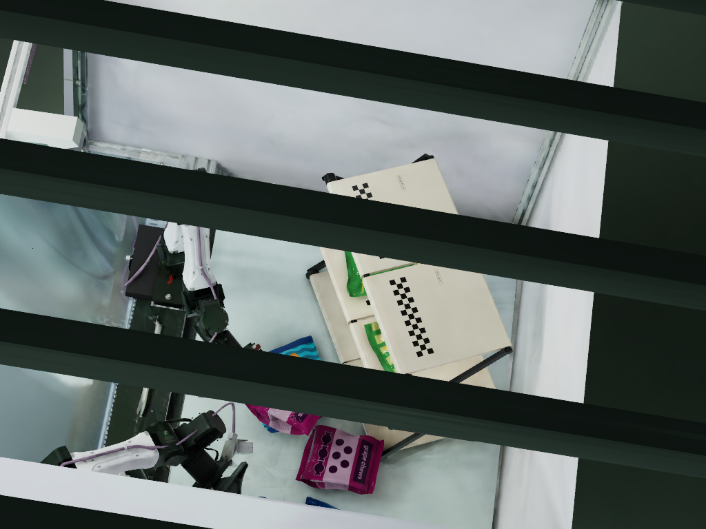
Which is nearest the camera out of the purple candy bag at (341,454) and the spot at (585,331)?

The spot at (585,331).

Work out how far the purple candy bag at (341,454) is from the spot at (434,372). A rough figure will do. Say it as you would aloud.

Twenty-seven centimetres.

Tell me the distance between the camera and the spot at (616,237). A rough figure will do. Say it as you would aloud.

Five hundred eighty-eight centimetres.

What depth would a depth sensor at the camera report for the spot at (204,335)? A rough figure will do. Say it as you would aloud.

Four hundred forty-eight centimetres.

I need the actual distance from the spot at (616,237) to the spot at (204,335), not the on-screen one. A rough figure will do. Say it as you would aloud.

One hundred seventy-seven centimetres.

